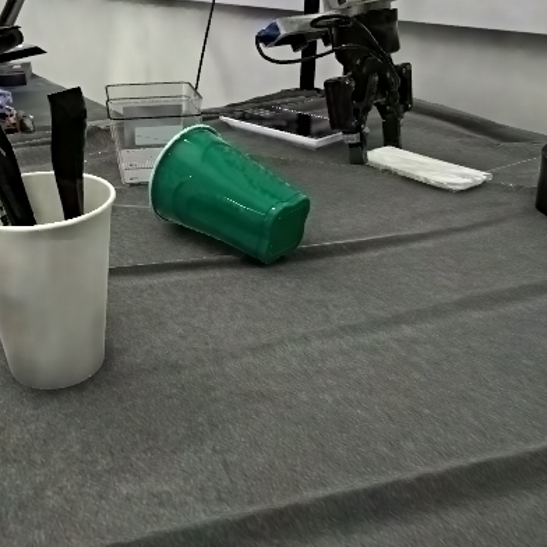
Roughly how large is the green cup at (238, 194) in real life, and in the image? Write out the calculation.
Actual size ≈ 13.9 cm
Edge pixels: (155, 161), (305, 222)
Size in pixels = √((305 - 155)² + (222 - 161)²) = 162 px
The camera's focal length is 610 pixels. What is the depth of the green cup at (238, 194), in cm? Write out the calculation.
Distance from the camera = focal length · actual size / size in pixels = 610 · 13.9 / 162 = 52.3 cm
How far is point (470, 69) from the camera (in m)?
0.890
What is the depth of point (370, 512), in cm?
28.2
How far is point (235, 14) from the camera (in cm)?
133.5
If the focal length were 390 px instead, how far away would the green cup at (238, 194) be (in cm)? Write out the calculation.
Distance from the camera = focal length · actual size / size in pixels = 390 · 13.9 / 162 = 33.5 cm
